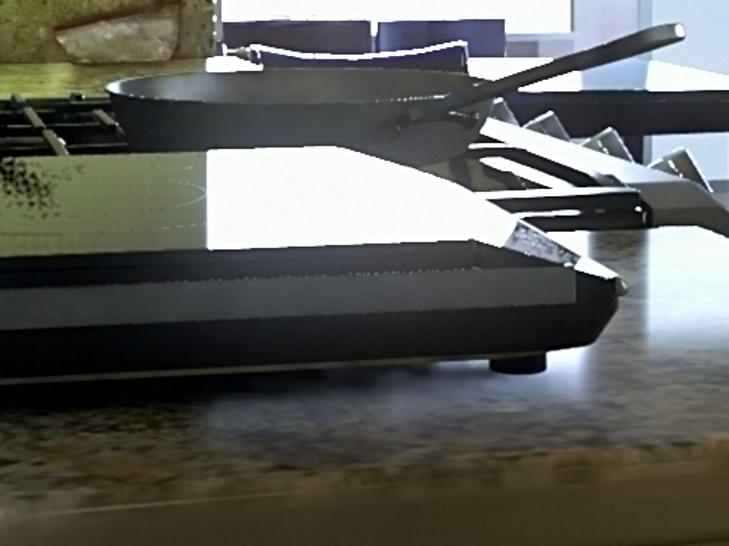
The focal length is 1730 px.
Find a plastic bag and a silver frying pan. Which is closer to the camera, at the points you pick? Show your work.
Plastic bag: at (149, 27), depth: about 246.4 cm
Silver frying pan: at (180, 121), depth: about 107.0 cm
Depths: 107.0 < 246.4
Answer: silver frying pan
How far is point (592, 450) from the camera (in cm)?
60.3
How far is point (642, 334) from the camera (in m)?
0.776
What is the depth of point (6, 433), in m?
0.631
